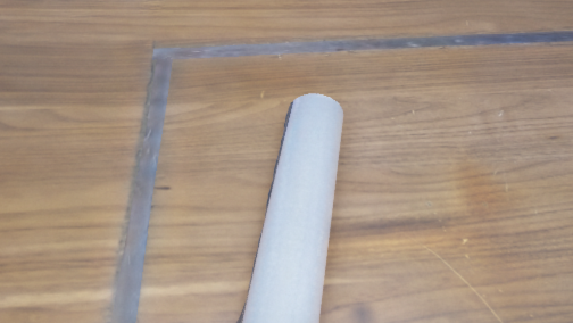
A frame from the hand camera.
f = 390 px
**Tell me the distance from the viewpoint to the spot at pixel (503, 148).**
341 millimetres.

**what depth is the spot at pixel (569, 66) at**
403 millimetres.

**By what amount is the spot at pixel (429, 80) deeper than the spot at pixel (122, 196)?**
82 millimetres.

